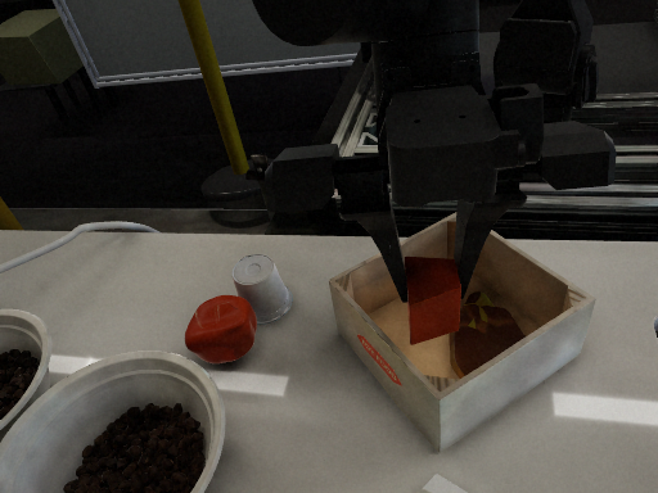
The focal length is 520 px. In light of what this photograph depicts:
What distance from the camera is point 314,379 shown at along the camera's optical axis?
407 mm

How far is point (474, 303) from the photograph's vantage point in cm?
41.9

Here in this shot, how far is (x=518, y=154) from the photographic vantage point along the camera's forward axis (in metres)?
0.22

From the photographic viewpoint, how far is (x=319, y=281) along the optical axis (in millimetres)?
488

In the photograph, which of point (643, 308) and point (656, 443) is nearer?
point (656, 443)

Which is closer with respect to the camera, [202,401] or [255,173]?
[202,401]

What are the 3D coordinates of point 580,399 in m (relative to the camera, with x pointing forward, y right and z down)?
(0.359, 0.173, 0.106)

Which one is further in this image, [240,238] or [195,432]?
[240,238]

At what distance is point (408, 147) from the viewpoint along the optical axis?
220mm

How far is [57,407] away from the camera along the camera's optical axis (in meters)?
0.37

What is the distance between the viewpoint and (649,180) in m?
0.56

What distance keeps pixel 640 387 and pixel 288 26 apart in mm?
332

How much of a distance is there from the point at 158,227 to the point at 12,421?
1.81 metres

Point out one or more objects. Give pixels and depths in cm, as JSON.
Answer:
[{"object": "red block", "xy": [435, 281], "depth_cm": 31.7}, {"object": "white small cup", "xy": [248, 277], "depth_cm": 43.8}, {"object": "dark brown chunks", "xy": [149, 465], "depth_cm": 35.1}]

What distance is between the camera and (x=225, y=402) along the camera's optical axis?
403 mm

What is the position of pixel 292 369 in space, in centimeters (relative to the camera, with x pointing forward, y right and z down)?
(41.7, -2.9, 9.8)

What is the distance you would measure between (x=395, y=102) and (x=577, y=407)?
0.25 metres

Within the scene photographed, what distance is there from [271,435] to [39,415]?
0.529 ft
